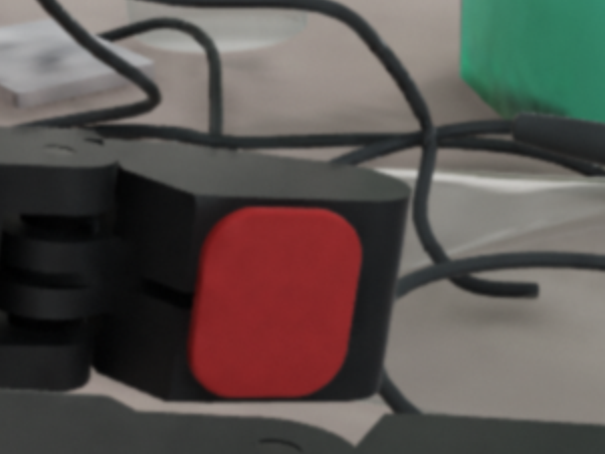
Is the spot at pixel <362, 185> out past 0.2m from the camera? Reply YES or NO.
YES
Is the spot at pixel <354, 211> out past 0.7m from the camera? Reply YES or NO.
NO
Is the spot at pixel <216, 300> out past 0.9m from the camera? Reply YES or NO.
NO
